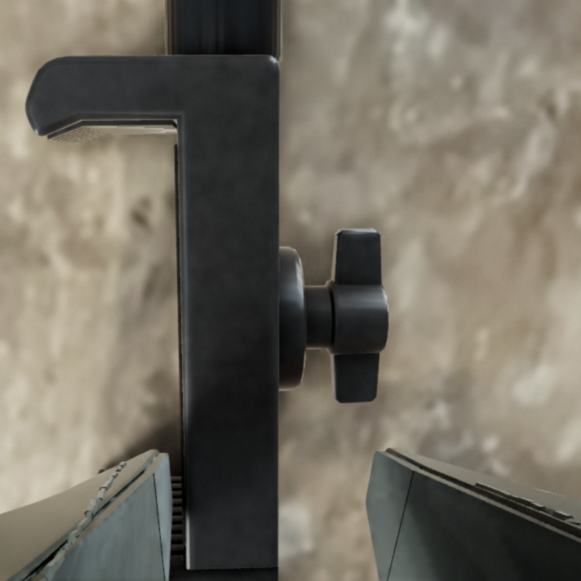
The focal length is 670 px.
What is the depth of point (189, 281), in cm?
9.0
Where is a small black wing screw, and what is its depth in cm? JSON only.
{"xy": [361, 324], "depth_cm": 10.1}
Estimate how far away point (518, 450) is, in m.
0.129
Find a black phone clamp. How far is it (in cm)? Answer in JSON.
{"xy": [223, 462], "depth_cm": 9.4}
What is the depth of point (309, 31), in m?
0.113
